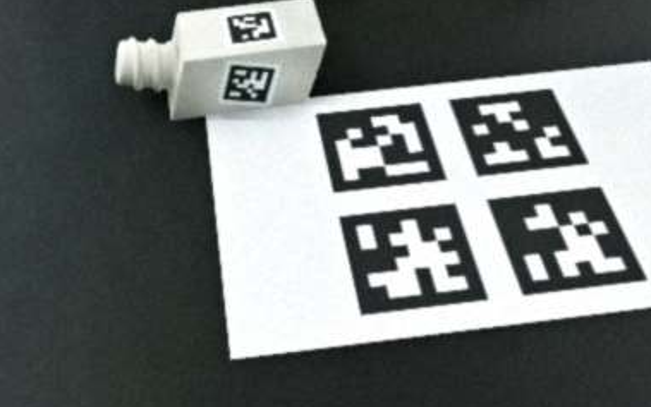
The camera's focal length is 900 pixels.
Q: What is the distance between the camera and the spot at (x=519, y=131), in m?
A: About 0.395 metres.
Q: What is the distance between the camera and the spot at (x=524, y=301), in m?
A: About 0.337 metres.
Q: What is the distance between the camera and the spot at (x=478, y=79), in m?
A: About 0.417 metres.
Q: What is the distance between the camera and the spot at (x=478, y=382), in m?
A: About 0.315 metres.
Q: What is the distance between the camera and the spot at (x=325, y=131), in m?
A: About 0.395 metres.
